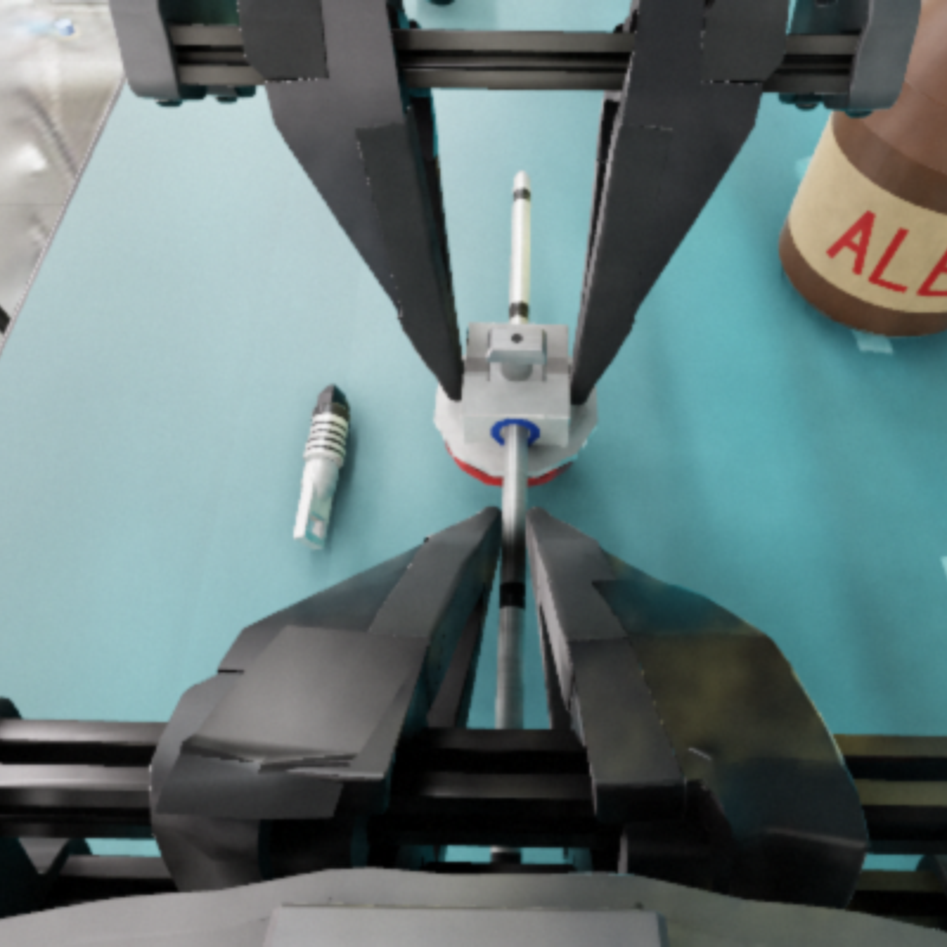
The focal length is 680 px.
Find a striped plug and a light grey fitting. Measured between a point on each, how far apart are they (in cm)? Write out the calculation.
Striped plug: at (323, 474), depth ≈ 20.3 cm
Light grey fitting: at (526, 363), depth ≈ 17.2 cm
Gap in the image plane ≈ 6.7 cm
Depth gap = 20.3 − 17.2 = 3.1 cm
Distance = √(gap in the image plane² + depth gap²) = √(6.7² + 3.1²) = 7.4 cm
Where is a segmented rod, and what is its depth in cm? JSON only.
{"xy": [507, 616], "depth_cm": 15.1}
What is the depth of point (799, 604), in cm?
19.6
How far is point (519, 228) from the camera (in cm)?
21.8
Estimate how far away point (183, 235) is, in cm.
26.8
